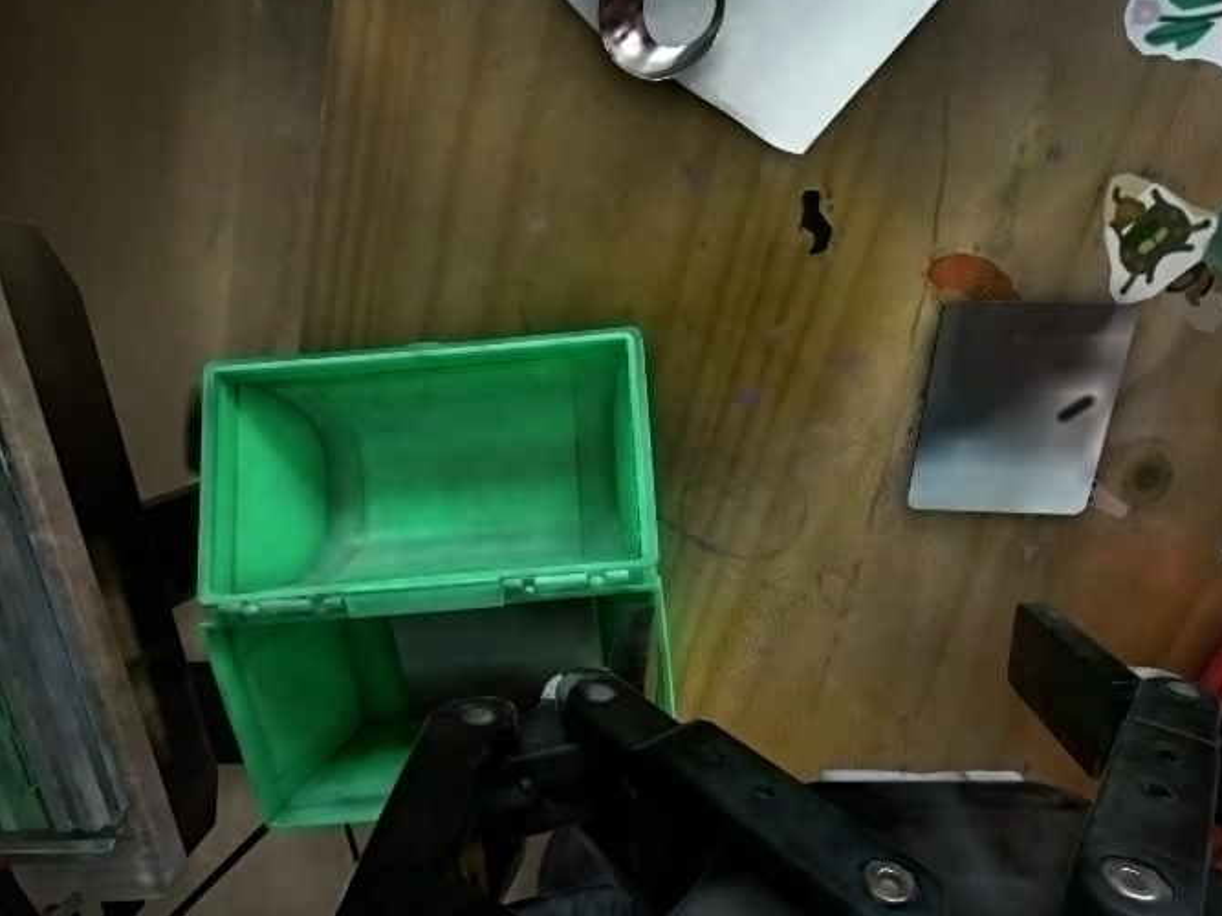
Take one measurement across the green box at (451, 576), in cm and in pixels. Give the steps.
Physical size ≈ 13.9 cm
Edges: (198, 599), (657, 559)
Apparent size = √((657 - 198)² + (599 - 559)²) = 461 px
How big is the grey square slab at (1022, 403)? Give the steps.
Physical size ≈ 7.6 cm
Edges: (1002, 512), (1041, 302)
Apparent size = √((1041 - 1002)² + (512 - 302)²) = 214 px
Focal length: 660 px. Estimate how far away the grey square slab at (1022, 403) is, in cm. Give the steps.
Distance = focal length × physical size / apparent size = 660 × 7.6 / 214 = 23.4 cm
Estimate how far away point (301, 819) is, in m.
0.221
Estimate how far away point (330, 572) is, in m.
0.229
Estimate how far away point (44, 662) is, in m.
0.518
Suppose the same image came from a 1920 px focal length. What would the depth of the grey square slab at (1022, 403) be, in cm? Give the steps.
Distance = focal length × physical size / apparent size = 1920 × 7.6 / 214 = 68.2 cm
